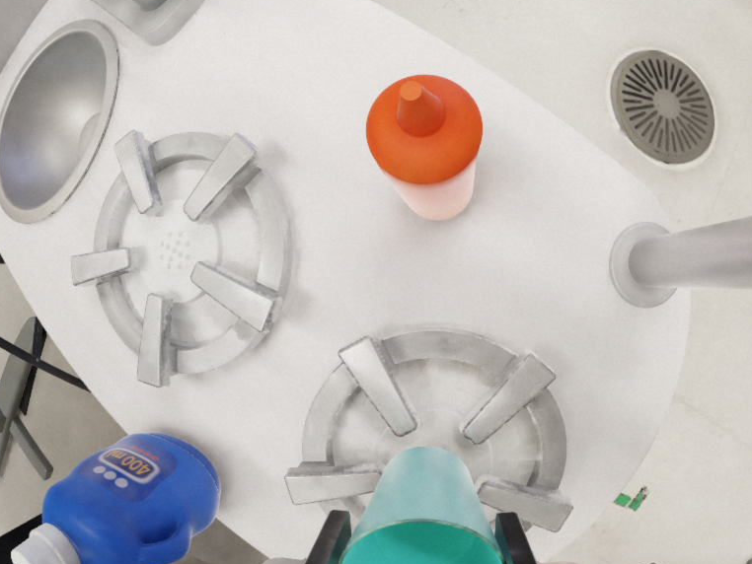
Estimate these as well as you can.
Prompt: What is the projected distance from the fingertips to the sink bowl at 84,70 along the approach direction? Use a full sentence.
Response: Moving straight along its axis, the tool tip reaches the level of the sink bowl after 4.8 inches.

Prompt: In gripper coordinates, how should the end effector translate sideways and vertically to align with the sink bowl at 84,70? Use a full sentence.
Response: To line the gripper up with the sink bowl at 84,70 in its own frame, it should move 11.7 inches left and 10.0 inches up.

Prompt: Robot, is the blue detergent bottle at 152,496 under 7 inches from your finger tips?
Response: yes

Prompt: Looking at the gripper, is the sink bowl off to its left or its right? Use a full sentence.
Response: The lateral correction needed for the sink bowl is to the left.

